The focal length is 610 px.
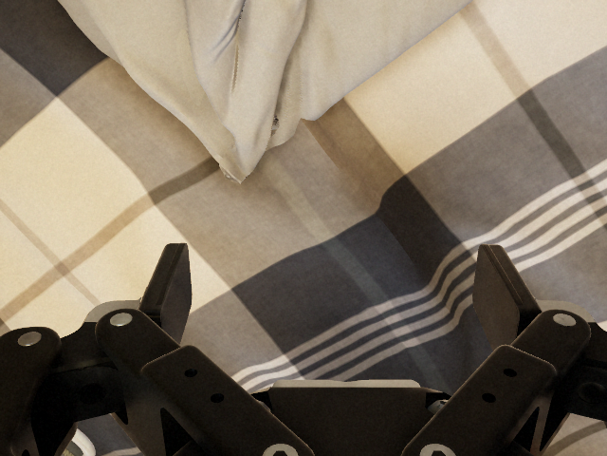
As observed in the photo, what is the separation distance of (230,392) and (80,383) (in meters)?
0.04

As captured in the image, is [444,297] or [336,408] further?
[444,297]

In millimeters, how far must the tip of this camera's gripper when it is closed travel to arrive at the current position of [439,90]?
177

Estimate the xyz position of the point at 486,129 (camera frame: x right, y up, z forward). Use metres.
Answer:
(0.104, 0.056, 0.348)

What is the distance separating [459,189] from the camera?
36.4cm

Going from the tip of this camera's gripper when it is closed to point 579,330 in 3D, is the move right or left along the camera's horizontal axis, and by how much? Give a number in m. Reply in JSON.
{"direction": "right", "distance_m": 0.052}

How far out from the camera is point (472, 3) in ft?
1.01

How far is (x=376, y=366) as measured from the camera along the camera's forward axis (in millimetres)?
420

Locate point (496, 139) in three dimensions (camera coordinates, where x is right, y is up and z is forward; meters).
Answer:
(0.110, 0.051, 0.349)

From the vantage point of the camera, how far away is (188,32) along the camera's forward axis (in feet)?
1.01

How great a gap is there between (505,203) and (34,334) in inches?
11.69

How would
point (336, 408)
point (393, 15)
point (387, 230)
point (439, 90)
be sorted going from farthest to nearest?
point (387, 230), point (439, 90), point (393, 15), point (336, 408)

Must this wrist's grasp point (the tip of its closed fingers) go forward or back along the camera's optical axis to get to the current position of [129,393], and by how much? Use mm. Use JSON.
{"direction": "back", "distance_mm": 66}

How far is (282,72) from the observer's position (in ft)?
0.94

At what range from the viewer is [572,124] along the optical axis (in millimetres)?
342

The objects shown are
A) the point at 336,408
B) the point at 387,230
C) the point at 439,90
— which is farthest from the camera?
the point at 387,230

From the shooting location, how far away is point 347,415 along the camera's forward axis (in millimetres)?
115

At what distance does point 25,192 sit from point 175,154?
98 mm

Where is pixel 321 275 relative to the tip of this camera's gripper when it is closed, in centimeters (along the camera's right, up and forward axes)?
(0.2, -2.2, 19.6)

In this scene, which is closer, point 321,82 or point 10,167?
point 321,82

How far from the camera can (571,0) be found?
305 millimetres

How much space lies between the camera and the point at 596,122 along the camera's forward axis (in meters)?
0.34

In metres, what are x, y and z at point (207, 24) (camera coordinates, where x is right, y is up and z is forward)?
(-0.043, 0.092, 0.276)

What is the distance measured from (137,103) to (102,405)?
0.23 m

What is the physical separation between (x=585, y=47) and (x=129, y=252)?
0.943 ft

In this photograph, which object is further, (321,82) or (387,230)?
(387,230)

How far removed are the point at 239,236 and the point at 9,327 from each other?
0.18 metres
